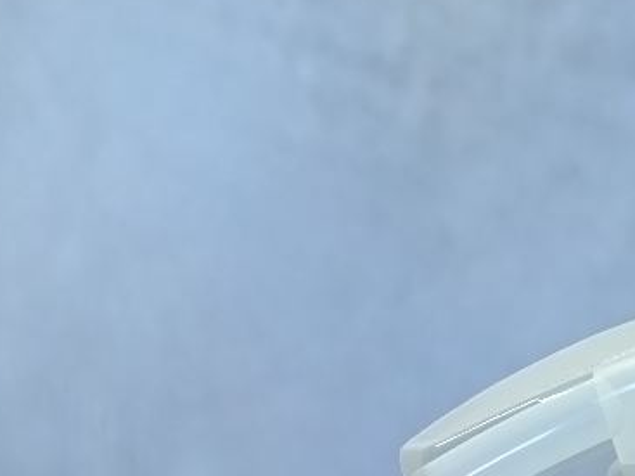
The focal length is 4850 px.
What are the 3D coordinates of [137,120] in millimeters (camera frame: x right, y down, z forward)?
(-25, -17, 687)

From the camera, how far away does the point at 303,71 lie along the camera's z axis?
69.8 centimetres

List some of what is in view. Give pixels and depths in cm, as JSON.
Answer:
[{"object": "clear soap dispenser bottle", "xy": [568, 435], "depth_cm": 39.2}]

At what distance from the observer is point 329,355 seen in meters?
0.696

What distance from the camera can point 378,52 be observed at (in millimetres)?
703

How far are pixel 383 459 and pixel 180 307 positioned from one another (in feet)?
0.124

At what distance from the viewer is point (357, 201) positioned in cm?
70.0

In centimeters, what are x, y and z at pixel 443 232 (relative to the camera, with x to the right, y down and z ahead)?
(1.8, -0.1, 70.5)

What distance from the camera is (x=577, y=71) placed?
2.347ft

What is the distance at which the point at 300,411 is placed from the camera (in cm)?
69.4

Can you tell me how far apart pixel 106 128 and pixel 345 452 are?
5.8 cm

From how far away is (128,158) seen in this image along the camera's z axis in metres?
0.686

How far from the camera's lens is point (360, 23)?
70.2 centimetres
